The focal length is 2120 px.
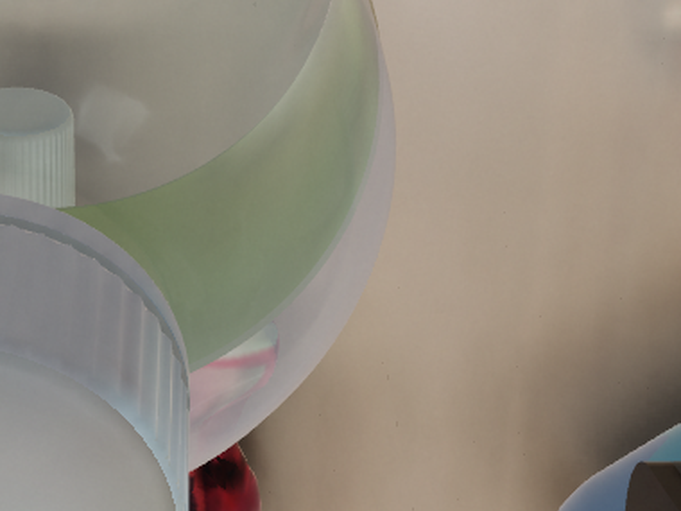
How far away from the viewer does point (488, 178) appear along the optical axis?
300 mm

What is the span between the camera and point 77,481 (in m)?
0.129

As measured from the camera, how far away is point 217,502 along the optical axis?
1.001 ft

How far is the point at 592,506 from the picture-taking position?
11.71 inches

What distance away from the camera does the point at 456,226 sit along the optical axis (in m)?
0.304

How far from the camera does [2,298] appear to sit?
0.128 m

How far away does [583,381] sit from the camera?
319 millimetres
